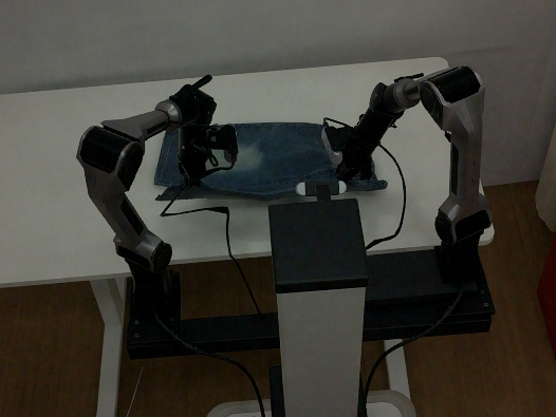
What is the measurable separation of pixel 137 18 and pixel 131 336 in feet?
2.881

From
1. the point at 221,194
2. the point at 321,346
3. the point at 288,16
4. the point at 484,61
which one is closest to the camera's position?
the point at 321,346

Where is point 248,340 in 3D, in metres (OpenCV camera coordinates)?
(-0.057, 0.259, 1.809)

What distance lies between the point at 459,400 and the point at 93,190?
1.461 meters

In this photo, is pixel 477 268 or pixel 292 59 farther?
pixel 292 59

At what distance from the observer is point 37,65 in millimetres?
2367

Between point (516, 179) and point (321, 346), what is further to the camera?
point (516, 179)

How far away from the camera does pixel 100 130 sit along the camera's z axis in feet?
5.049

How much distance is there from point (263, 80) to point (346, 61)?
25.7cm

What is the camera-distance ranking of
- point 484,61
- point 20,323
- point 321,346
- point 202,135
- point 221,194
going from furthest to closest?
point 20,323
point 484,61
point 221,194
point 202,135
point 321,346

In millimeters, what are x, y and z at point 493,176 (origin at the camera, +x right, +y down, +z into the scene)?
(693, -102, 2985)

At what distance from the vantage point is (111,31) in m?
2.314

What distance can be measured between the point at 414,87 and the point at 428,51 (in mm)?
863

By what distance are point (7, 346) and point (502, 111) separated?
164.2 cm

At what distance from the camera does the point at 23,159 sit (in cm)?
225.2

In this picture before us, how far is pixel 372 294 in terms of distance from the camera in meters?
1.827

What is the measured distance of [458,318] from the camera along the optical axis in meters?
1.820

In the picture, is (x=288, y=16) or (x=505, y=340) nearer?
(x=288, y=16)

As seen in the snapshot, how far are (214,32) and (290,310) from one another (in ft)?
4.096

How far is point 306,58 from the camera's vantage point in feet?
8.127

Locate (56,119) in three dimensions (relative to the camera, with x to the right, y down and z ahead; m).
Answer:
(-0.563, -0.226, 2.334)

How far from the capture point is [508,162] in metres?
2.938

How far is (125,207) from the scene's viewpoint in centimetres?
161.0
